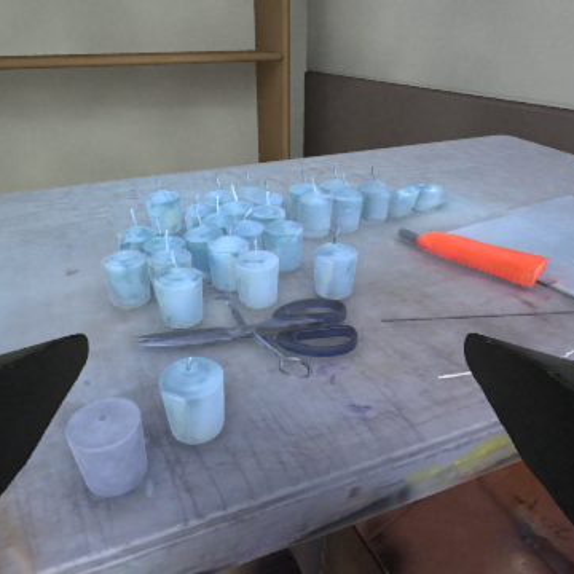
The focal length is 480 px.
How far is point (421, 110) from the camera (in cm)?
124.3
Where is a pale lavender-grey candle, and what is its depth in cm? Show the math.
Location: (93, 434)
Edge pixels: (97, 398), (117, 495)
Apparent size = √((117 − 97)² + (495 − 398)²) = 99 px
Actual size ≈ 5.3 cm
Distance from the camera = focal length × actual size / apparent size = 480 × 5.3 / 99 = 25.7 cm
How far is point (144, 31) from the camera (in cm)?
162.2
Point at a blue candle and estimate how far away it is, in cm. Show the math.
Location: (196, 377)
Edge pixels: (185, 357), (206, 441)
Apparent size = √((206 − 185)² + (441 − 357)²) = 87 px
Actual size ≈ 5.2 cm
Distance from the camera = focal length × actual size / apparent size = 480 × 5.2 / 87 = 28.7 cm
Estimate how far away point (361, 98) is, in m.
1.507
